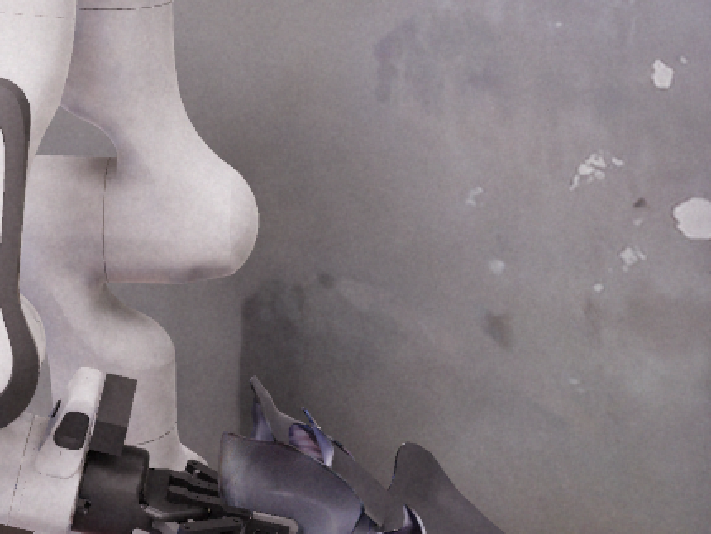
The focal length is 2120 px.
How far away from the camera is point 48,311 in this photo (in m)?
1.836

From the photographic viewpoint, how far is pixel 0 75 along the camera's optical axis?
1567mm

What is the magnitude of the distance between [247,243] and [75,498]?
1.012ft

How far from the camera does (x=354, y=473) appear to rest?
175.7cm

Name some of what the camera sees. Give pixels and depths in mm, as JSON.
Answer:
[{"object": "dark grey curved sheet", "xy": [271, 463], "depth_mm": 1667}]

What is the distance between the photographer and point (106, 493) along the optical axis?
1.639 metres

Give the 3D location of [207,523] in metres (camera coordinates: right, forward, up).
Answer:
(-0.114, 1.641, -0.198)

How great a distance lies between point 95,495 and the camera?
5.373 feet

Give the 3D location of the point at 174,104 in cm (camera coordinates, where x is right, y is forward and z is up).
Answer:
(-15.5, 181.1, 13.9)

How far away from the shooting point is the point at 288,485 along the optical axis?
65.80 inches

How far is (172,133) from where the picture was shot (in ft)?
5.914

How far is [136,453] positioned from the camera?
5.453 ft
